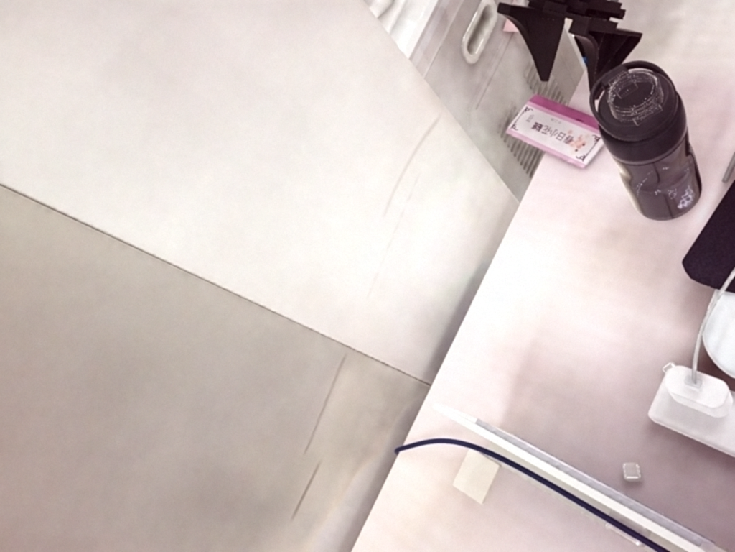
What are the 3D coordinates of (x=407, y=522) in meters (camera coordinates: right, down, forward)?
(0.046, 0.285, 0.666)

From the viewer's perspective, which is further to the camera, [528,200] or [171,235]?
[528,200]

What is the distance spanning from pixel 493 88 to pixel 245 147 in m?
0.451

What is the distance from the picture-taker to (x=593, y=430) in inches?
23.25

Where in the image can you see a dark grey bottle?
(662, 199)

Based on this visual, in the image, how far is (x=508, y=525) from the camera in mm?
603

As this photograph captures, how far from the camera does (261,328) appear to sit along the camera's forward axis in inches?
20.95

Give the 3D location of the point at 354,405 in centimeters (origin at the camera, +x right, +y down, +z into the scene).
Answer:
(-1.5, 14.9, 66.6)

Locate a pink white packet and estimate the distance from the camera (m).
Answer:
[558, 126], 0.740 m

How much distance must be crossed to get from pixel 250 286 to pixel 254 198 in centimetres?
7.9

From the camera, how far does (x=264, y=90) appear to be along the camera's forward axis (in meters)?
0.464

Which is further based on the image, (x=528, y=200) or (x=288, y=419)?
(x=528, y=200)

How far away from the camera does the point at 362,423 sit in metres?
0.687

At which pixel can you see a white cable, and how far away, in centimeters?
(727, 283), 46.3 centimeters

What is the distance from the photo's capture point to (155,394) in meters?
0.472

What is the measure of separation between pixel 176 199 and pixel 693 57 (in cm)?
61.5

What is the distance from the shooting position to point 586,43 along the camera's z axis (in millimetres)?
591

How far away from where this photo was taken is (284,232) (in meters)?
0.520

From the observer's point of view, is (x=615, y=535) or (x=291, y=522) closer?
(x=615, y=535)

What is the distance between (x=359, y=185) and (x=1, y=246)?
31.4cm
